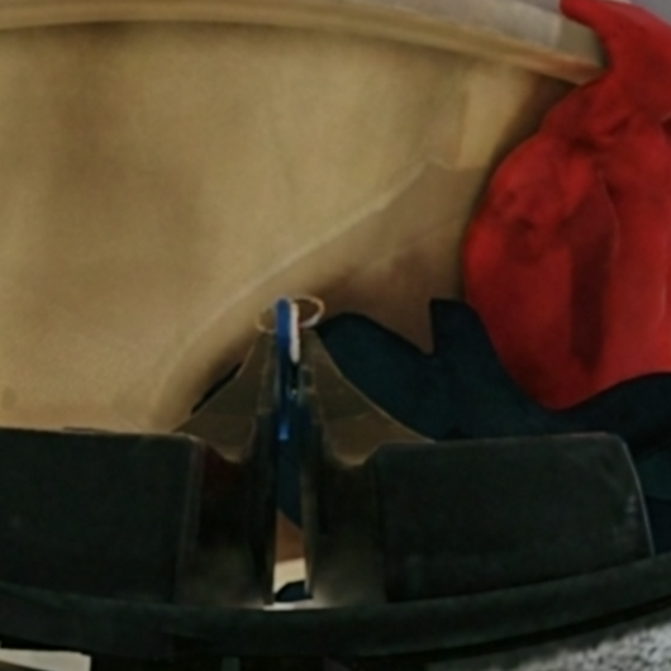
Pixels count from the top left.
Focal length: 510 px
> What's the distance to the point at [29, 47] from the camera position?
about 136 mm
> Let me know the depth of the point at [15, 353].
about 177 mm
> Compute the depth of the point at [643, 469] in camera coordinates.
about 188 mm
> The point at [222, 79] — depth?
about 167 mm
